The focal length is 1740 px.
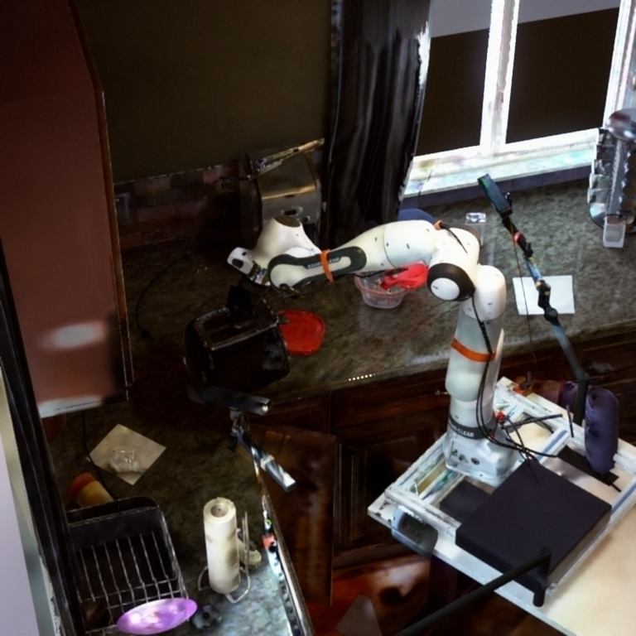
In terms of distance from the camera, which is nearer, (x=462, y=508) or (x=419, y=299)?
(x=462, y=508)

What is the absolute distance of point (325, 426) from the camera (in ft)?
15.929

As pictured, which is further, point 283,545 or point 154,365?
point 154,365

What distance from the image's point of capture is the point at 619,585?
4.359m

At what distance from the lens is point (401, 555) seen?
5.429m

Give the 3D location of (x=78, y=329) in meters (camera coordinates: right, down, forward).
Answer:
(-0.528, 0.025, 3.830)

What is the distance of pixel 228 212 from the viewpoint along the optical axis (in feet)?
16.515

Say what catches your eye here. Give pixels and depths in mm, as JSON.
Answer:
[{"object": "cabinet door", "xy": [104, 165], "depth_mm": 3546}, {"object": "paper napkin", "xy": [118, 438], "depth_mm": 4569}, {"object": "white paper towel roll", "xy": [224, 529], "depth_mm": 4039}, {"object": "crumpled tissue", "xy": [128, 466], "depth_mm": 4471}, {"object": "rack", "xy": [133, 592], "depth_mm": 4197}]

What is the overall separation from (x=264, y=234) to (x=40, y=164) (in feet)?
3.098

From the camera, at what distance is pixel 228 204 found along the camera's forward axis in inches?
197.40

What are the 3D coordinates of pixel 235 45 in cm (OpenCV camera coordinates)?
(-22.0, -72.9, 464.0)

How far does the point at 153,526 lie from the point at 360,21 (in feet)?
4.749

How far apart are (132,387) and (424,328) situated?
83.1 cm

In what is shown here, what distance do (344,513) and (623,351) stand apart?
94.7 cm

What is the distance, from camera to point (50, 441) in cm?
456.5

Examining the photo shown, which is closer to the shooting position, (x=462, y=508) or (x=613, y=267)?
(x=462, y=508)

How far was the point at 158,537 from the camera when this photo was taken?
4.306 metres

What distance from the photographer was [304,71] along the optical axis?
4764 millimetres
